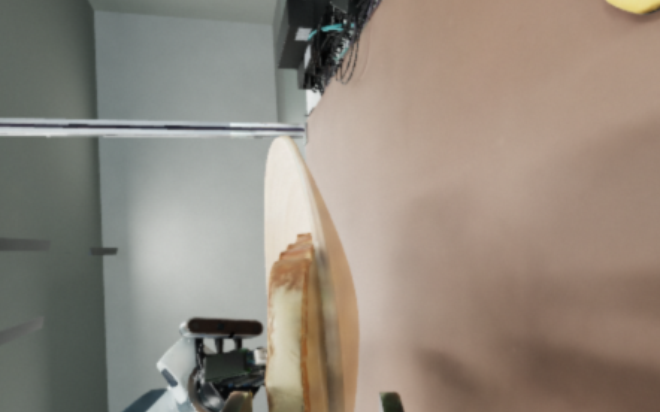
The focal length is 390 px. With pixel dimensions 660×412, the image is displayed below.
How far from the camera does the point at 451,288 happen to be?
19.34 inches

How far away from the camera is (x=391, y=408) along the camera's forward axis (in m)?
0.127

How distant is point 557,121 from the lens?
0.336 m

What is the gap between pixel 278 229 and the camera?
43.7cm

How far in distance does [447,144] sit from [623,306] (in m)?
0.275

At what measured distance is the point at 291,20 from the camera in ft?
3.264

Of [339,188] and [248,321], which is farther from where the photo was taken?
[339,188]

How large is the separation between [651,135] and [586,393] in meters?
0.200

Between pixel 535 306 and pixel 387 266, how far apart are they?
13.56 inches

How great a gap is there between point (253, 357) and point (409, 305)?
0.270m

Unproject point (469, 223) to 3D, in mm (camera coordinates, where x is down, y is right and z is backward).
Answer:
(21, 162, -455)

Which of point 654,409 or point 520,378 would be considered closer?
point 654,409

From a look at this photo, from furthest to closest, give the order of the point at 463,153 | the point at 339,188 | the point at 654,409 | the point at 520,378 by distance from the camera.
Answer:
the point at 339,188, the point at 463,153, the point at 520,378, the point at 654,409

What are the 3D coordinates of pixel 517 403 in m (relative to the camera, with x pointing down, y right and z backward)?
(0.198, 0.187, -0.378)

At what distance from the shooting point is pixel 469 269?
1.492ft

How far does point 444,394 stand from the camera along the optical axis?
1.671 feet

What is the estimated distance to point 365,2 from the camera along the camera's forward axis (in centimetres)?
77.5
